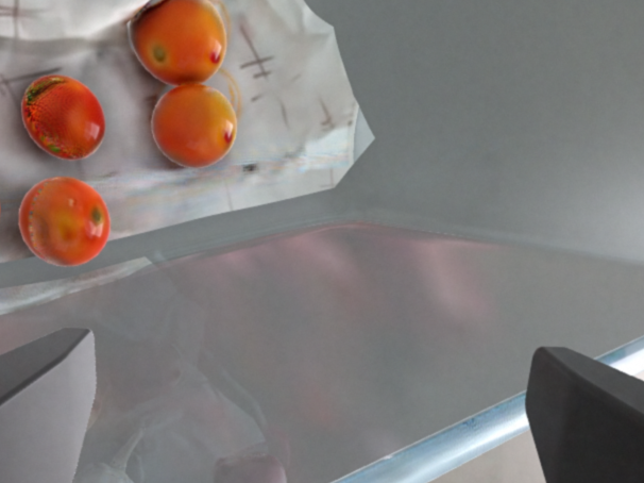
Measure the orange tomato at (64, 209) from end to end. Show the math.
Actual span ≈ 4.6 cm
Edge pixels: (64, 176), (64, 267)
Span in the image = 267 − 176 = 91 px
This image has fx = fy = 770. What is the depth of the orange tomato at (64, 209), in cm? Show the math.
Depth = focal length × actual span / span in the image = 770 × 4.6 / 91 = 38.9 cm
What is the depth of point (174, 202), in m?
0.454
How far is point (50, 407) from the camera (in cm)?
9.2
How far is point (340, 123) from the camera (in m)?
0.520
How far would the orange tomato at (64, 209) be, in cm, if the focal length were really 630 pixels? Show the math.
Depth = focal length × actual span / span in the image = 630 × 4.6 / 91 = 31.8 cm
